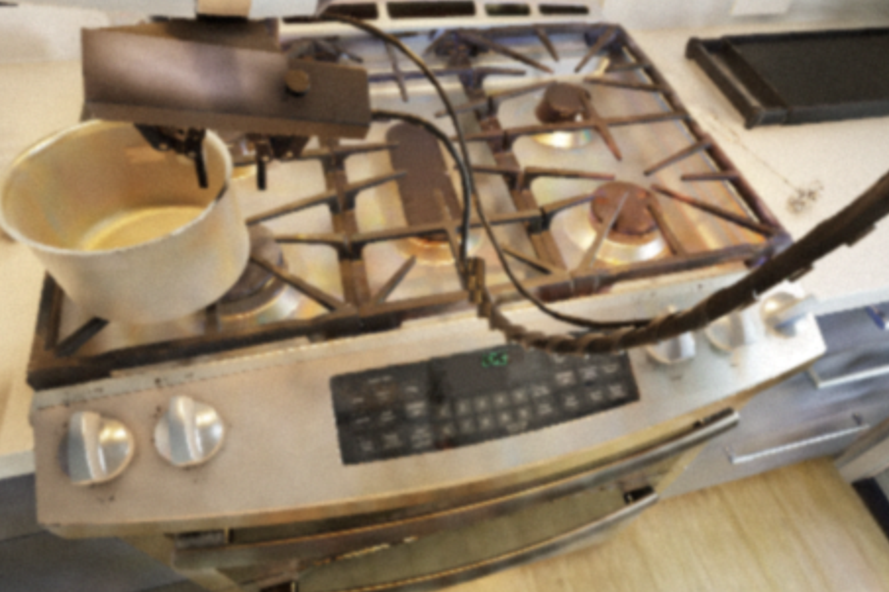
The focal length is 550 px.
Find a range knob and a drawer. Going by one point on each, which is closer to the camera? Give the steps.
Range knob: pixel (93, 445), depth ≈ 42.9 cm
Drawer: pixel (709, 465), depth ≈ 121.8 cm
Depths: 42.9 < 121.8
Answer: range knob
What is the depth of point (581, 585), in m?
1.285
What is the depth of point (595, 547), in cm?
133.7
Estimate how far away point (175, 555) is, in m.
0.548
